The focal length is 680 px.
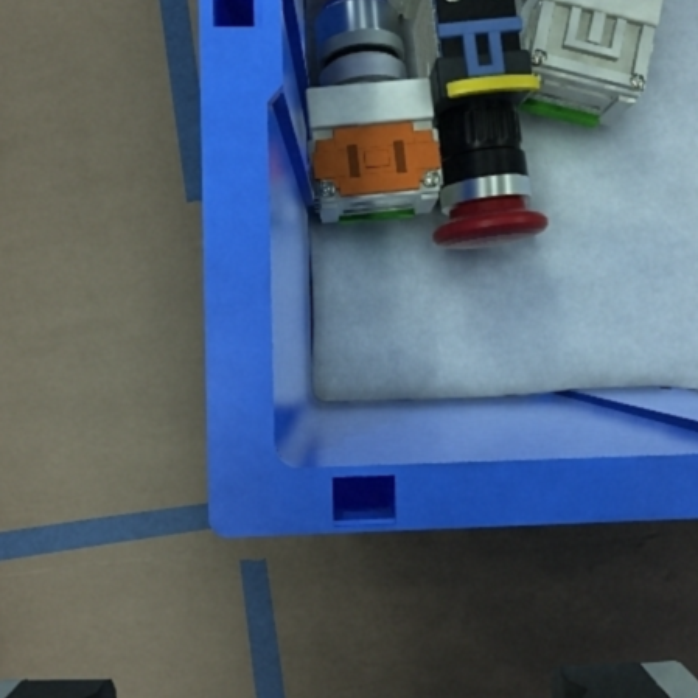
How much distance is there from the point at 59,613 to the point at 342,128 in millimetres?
208

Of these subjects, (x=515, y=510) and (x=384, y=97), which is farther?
(x=384, y=97)

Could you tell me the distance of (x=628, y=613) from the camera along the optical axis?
0.273 m

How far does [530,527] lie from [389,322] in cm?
10.5

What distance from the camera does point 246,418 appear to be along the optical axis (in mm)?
127

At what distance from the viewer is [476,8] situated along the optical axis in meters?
0.199

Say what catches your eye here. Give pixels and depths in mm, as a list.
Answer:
- red push button (464, 8): 199 mm

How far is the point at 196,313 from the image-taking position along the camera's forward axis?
267 mm

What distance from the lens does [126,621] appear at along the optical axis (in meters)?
0.267

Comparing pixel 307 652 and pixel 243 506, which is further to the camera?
pixel 307 652

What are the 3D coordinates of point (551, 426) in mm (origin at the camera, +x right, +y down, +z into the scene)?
(51, 19, 170)

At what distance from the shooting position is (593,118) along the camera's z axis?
0.746ft

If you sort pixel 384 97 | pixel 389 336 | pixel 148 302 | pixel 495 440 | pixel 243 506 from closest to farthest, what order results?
1. pixel 243 506
2. pixel 495 440
3. pixel 384 97
4. pixel 389 336
5. pixel 148 302

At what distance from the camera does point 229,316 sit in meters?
0.127

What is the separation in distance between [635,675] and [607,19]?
0.198 m

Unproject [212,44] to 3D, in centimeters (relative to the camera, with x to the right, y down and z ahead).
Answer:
(-2.5, -5.7, 12.6)

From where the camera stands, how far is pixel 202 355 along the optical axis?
0.267 m

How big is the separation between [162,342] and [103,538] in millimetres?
78
